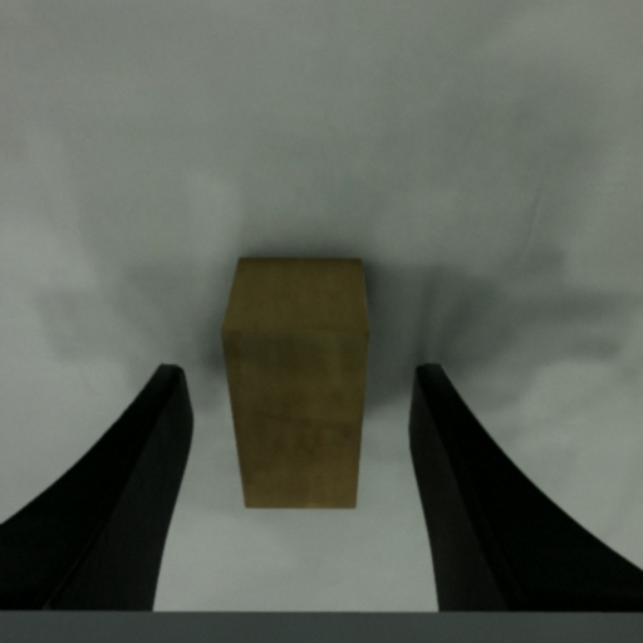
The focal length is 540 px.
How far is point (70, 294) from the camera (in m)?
0.134
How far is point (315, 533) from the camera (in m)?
0.199
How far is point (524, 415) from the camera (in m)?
0.160
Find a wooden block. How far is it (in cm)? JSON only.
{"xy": [297, 446], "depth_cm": 12.5}
